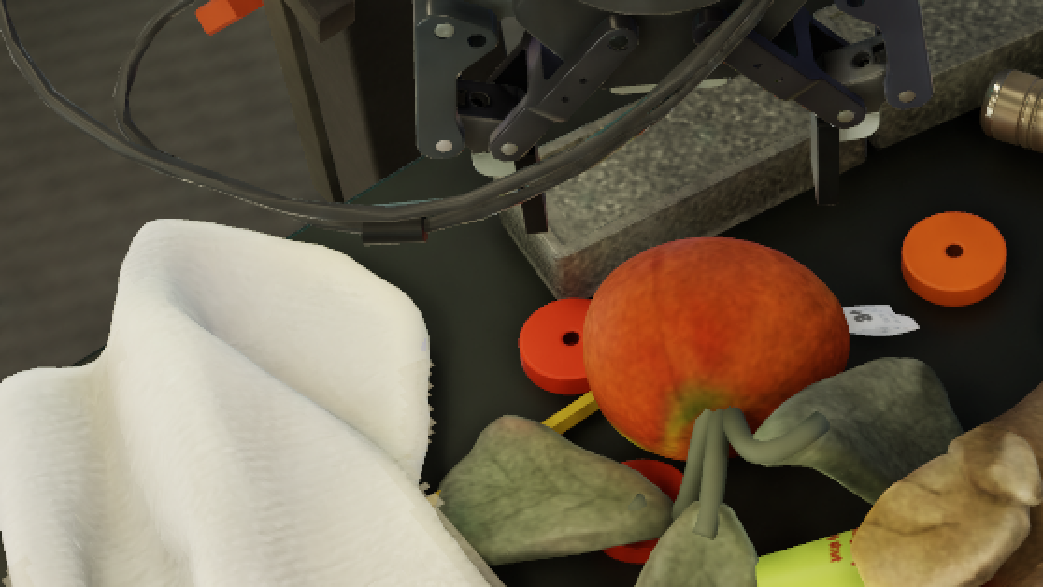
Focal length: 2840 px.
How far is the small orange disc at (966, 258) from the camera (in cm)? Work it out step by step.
Actual size ~ 3.5 cm
Endpoints: (900, 258), (1005, 258)
Size in the image = 1005 - 900 = 105 px
Depth = focal length * actual size / size in the image = 2840 * 3.5 / 105 = 94.7 cm
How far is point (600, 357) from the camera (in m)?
0.90
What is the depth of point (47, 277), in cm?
198.4
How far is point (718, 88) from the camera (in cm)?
100.7
